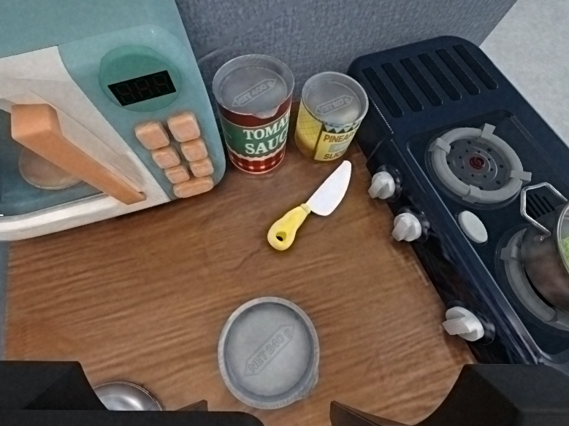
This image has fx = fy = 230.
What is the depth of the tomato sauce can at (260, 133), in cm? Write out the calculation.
Actual size ≈ 5.9 cm
Edges: (225, 138), (286, 131)
Size in pixels = sqrt((286 - 225)^2 + (138 - 131)^2) = 61 px
Depth = focal length * actual size / size in pixels = 230 * 5.9 / 61 = 22.2 cm
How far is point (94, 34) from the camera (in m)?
0.106
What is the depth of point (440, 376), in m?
0.195
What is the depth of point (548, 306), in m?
0.169
